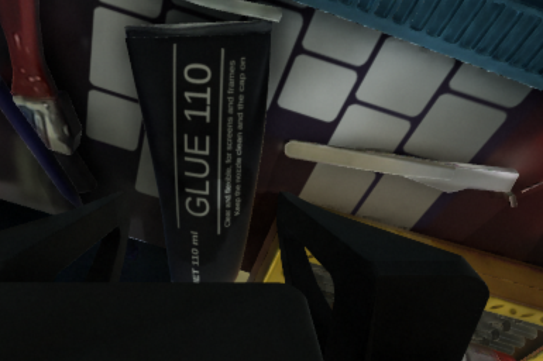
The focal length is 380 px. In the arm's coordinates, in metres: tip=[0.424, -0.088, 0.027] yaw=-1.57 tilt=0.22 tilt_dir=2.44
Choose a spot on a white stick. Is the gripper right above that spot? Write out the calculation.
White stick: at (473, 175)
Spot straight below the gripper: (209, 180)
Gap right in the image ~ 0.113 m
Gap up in the image ~ -0.003 m
Image right, in the arm's axes = (cos(yaw), sin(yaw)) = (cos(-1.57), sin(-1.57)) = (0.001, -1.000)
Image up, in the arm's axes = (-sin(yaw), cos(yaw)) = (1.000, 0.001)
Move = gap right * image right + gap up * image up = 0.113 * (0.001, -1.000) + (-0.003) * (1.000, 0.001) = (-0.003, -0.113) m
New position = tip + move = (0.424, -0.088) + (-0.003, -0.113) = (0.421, -0.201) m
Length of the move = sqrt((-0.003)**2 + (-0.113)**2) = 0.113 m
Lined up (within 0.02 m)? 0.113 >= 0.02, so no
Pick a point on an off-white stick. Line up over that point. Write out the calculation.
Off-white stick: at (409, 168)
Spot straight below the gripper: (209, 180)
Gap right in the image ~ 0.085 m
Gap up in the image ~ -0.001 m
Image right, in the arm's axes = (cos(yaw), sin(yaw)) = (cos(-1.57), sin(-1.57)) = (0.001, -1.000)
Image up, in the arm's axes = (-sin(yaw), cos(yaw)) = (1.000, 0.001)
Move = gap right * image right + gap up * image up = 0.085 * (0.001, -1.000) + (-0.001) * (1.000, 0.001) = (-0.001, -0.085) m
New position = tip + move = (0.424, -0.088) + (-0.001, -0.085) = (0.423, -0.173) m
Length of the move = sqrt((-0.001)**2 + (-0.085)**2) = 0.085 m
Lined up before moving (within 0.02 m)? 0.085 >= 0.02, so no
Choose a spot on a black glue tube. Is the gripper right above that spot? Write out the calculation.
Black glue tube: at (203, 224)
Spot straight below the gripper: (209, 180)
Gap right in the image ~ -0.002 m
Gap up in the image ~ -0.021 m
Image right, in the arm's axes = (cos(yaw), sin(yaw)) = (cos(-1.57), sin(-1.57)) = (0.001, -1.000)
Image up, in the arm's axes = (-sin(yaw), cos(yaw)) = (1.000, 0.001)
Move = gap right * image right + gap up * image up = -0.002 * (0.001, -1.000) + (-0.021) * (1.000, 0.001) = (-0.021, 0.002) m
New position = tip + move = (0.424, -0.088) + (-0.021, 0.002) = (0.403, -0.086) m
Length of the move = sqrt((-0.021)**2 + 0.002**2) = 0.021 m
Lined up (within 0.02 m)? 0.021 >= 0.02, so no
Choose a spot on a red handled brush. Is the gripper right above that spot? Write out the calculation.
Red handled brush: at (50, 110)
Spot straight below the gripper: (209, 180)
Gap right in the image ~ -0.074 m
Gap up in the image ~ 0.018 m
Image right, in the arm's axes = (cos(yaw), sin(yaw)) = (cos(-1.57), sin(-1.57)) = (0.001, -1.000)
Image up, in the arm's axes = (-sin(yaw), cos(yaw)) = (1.000, 0.001)
Move = gap right * image right + gap up * image up = -0.074 * (0.001, -1.000) + 0.018 * (1.000, 0.001) = (0.018, 0.074) m
New position = tip + move = (0.424, -0.088) + (0.018, 0.074) = (0.442, -0.014) m
Length of the move = sqrt(0.018**2 + 0.074**2) = 0.076 m
Lined up (within 0.02 m)? 0.076 >= 0.02, so no
